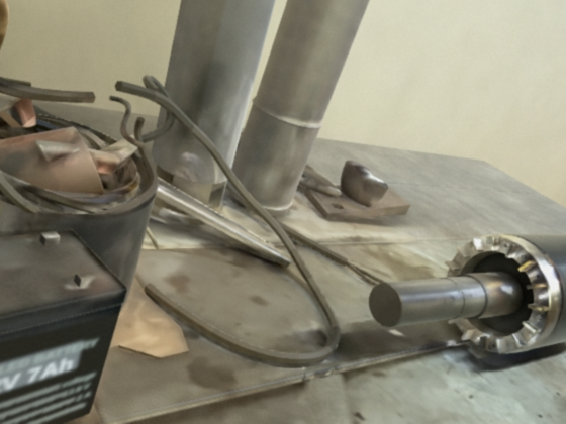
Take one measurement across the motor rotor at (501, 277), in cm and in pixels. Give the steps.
Physical span ~ 11.7 cm
Opposite edges: (501, 234), (501, 353)
Span in the image = 353 - 234 = 119 px
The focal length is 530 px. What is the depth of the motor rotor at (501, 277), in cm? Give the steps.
Depth = focal length * physical span / span in the image = 530 * 11.7 / 119 = 52.1 cm
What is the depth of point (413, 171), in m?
1.104
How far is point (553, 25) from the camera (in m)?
1.511
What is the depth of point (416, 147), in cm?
147.4
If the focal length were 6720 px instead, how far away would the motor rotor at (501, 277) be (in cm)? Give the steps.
Depth = focal length * physical span / span in the image = 6720 * 11.7 / 119 = 660.7 cm
